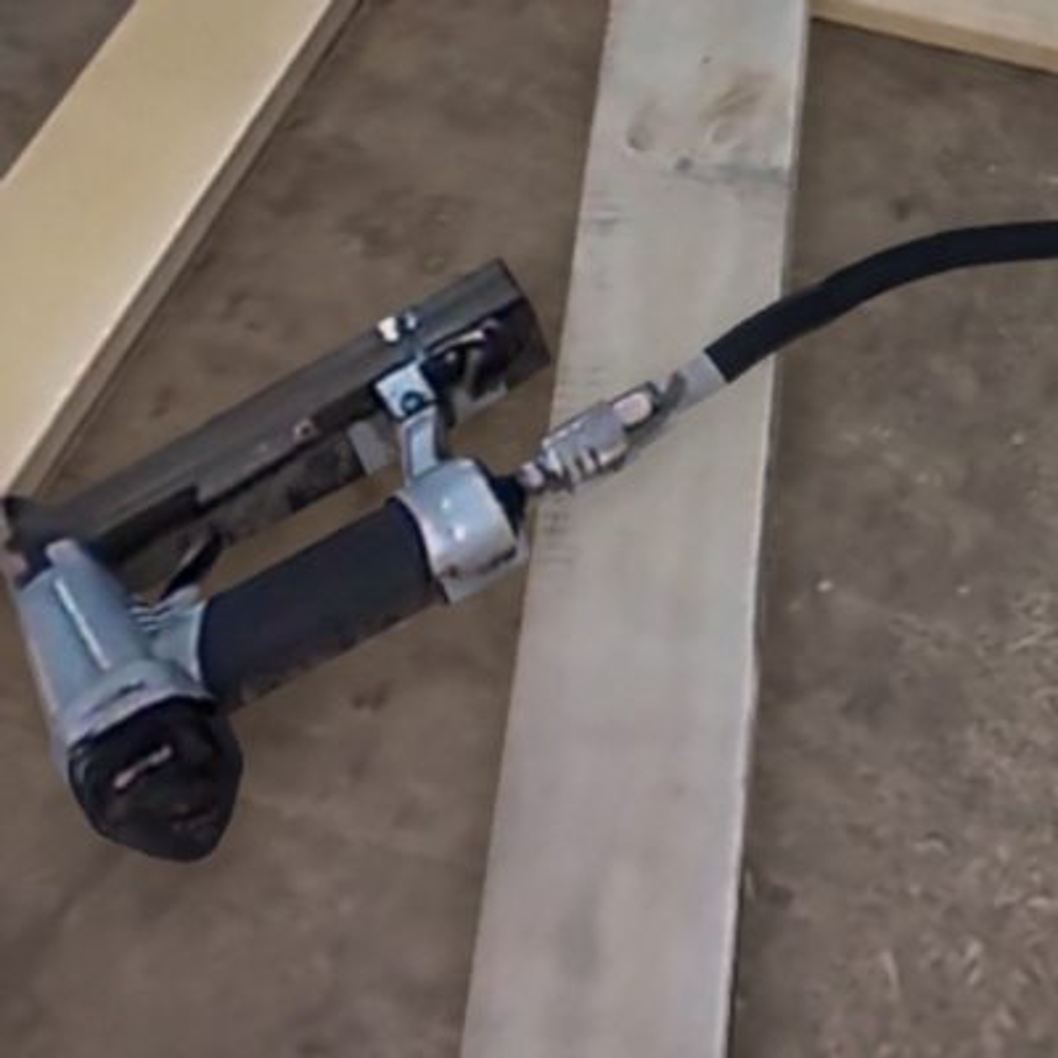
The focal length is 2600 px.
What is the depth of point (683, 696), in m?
0.852
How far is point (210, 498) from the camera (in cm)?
89.3
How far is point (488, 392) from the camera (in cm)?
93.3
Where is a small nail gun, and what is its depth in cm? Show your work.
Position in the image: (136, 667)
Edges: (47, 726), (525, 293)
Apparent size = √((525 − 47)² + (726 − 293)²) = 645 px
Physical size ≈ 22.3 cm
Depth = focal length × physical size ÷ apparent size = 2600 × 22.3 ÷ 645 = 89.9 cm
